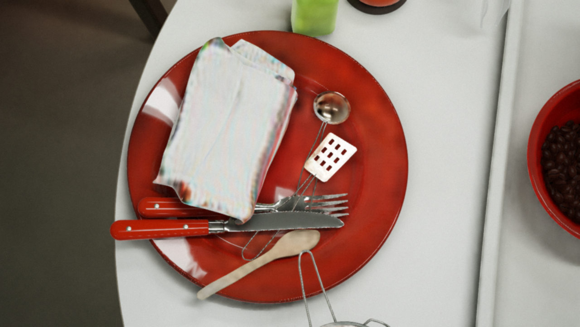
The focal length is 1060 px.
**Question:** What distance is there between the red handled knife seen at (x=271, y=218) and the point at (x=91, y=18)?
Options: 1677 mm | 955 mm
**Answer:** 955 mm

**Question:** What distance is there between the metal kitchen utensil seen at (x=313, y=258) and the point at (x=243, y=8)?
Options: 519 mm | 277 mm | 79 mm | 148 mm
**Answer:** 277 mm

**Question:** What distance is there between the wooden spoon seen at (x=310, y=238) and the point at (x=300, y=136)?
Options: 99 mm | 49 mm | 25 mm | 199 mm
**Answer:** 99 mm

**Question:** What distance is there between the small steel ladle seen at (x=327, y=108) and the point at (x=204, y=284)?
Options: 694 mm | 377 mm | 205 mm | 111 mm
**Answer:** 205 mm

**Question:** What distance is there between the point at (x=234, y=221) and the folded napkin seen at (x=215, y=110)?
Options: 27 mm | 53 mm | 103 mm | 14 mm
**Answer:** 103 mm

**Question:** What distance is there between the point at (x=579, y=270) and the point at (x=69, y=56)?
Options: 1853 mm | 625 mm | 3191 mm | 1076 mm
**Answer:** 1076 mm

